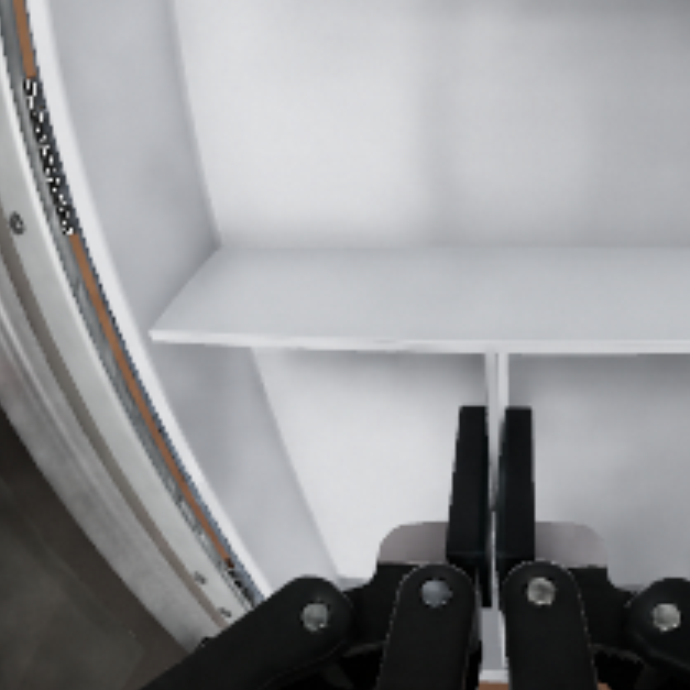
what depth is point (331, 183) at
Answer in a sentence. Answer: The distance between the lens and point (331, 183) is 11.7 cm.
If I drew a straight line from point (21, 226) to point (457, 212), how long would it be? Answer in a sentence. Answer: The vector from point (21, 226) to point (457, 212) has a length of 8.6 cm.
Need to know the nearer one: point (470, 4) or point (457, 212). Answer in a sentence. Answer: Out of point (470, 4) and point (457, 212), closest to the camera is point (470, 4).
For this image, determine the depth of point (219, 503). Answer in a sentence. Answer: Along the camera's viewing axis, point (219, 503) is 14.0 cm out.
